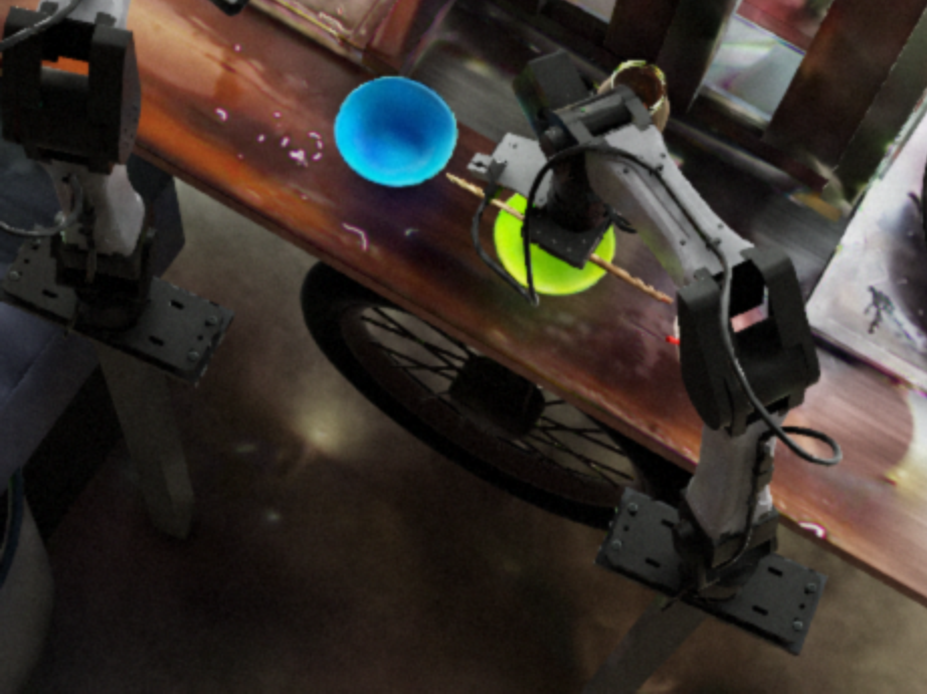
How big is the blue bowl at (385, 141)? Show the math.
True size ≈ 12.1 cm
Edges: (333, 131), (456, 131)
Size in the image = 456 − 333 = 123 px
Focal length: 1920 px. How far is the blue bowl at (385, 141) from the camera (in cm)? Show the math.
Distance from the camera = focal length × true size ÷ size in the image = 1920 × 12.1 ÷ 123 = 188.9 cm
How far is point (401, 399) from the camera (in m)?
2.618
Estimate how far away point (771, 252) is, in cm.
146.1
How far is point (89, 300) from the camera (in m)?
1.750
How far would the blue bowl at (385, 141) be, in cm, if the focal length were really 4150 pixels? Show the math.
Distance from the camera = focal length × true size ÷ size in the image = 4150 × 12.1 ÷ 123 = 408.3 cm
